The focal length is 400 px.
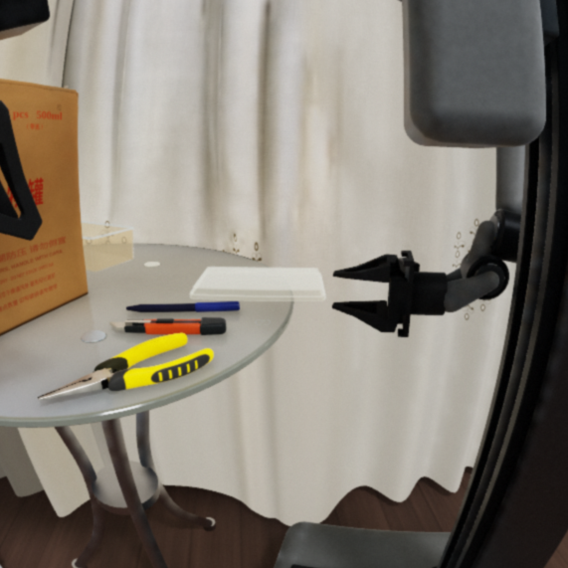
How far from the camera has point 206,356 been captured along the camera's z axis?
0.350 meters

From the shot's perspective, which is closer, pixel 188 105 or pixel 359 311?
pixel 359 311

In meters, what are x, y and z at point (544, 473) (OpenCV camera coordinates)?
(0.238, 0.193, 0.303)

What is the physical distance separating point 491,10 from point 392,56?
1.917 ft

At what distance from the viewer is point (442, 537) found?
680mm

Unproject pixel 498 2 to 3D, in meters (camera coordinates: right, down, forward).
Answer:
(0.130, -0.164, 0.175)

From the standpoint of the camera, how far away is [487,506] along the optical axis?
13.38 inches

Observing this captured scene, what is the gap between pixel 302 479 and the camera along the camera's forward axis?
841 millimetres

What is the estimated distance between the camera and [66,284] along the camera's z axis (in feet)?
1.523

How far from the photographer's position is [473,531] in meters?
0.362

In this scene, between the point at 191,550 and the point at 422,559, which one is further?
the point at 191,550

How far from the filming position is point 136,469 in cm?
68.0

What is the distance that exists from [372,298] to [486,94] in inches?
26.14

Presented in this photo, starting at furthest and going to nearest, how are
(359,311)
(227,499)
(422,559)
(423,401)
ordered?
(227,499), (423,401), (422,559), (359,311)

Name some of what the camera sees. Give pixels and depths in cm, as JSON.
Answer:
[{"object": "orange-handled cutter", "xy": [207, 327], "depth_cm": 40.9}, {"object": "translucent plastic box lid", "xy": [296, 283], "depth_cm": 53.2}]

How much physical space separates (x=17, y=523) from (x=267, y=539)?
26.58 inches

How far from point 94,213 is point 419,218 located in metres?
0.656

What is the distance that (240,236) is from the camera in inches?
28.23
